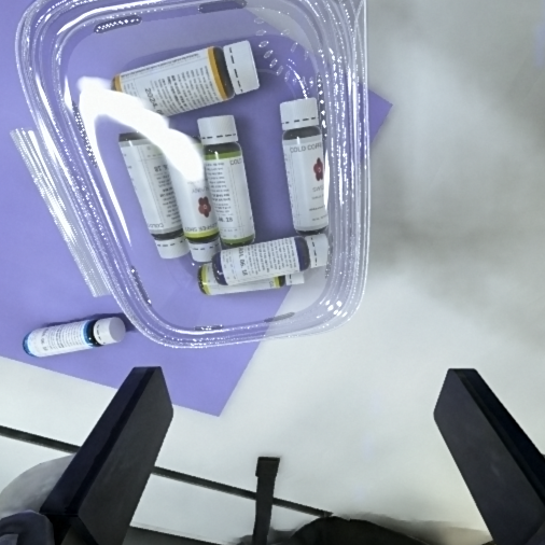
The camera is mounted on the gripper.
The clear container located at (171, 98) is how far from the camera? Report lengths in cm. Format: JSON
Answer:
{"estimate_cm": 13.9}
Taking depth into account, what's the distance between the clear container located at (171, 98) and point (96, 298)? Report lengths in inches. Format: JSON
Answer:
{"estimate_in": 7.4}
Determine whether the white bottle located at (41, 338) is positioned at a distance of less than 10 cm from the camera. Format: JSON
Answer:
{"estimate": false}
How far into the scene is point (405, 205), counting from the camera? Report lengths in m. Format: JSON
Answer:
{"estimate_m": 0.219}
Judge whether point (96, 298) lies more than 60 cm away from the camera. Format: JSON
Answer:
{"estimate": false}
